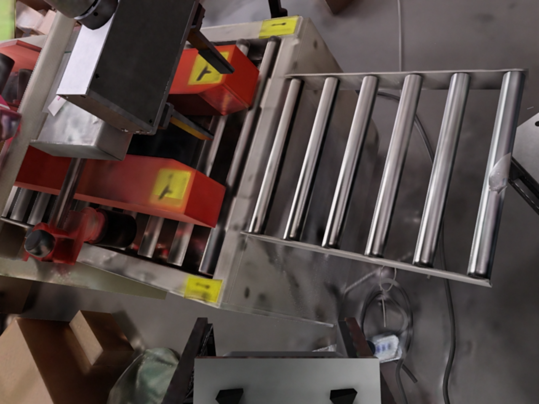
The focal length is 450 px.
How much should the hand move in the plane at right angles to the fingers to point right at the spot at pixel (94, 17)?
You'd go 5.9in left and 6.0in up.

how far in front of the tool tip is the spot at pixel (94, 17), along the approach
The spot at pixel (94, 17) is 9.9in ahead.

How far must the end effector travel sideways and vertically to aim directly at the spot at pixel (142, 35)?
Adjust 4.7in left and 5.6in up.

How far left or right should I steer the arm to line up with the spot at pixel (197, 129)?
Should be 3.3in left.

